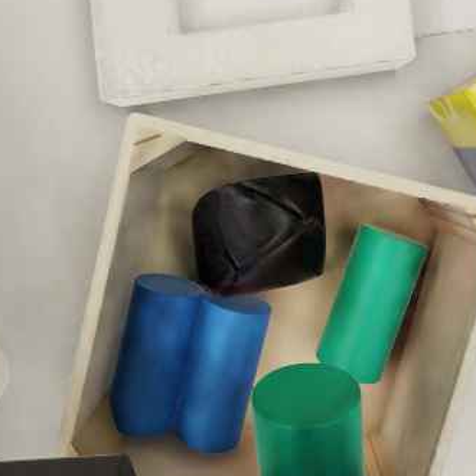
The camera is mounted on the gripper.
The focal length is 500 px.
The blue block at (143, 390) width? Measure in mm. Number only.
28
How long is the blue block at (143, 390) physically? Measure in mm. Number only.
65
which one closer to camera, the green cylinder at (293, 470) or the blue block at (143, 390)?
green cylinder
Distance of the green block at (393, 257) from the lens? Measure in mm. Number only.
192
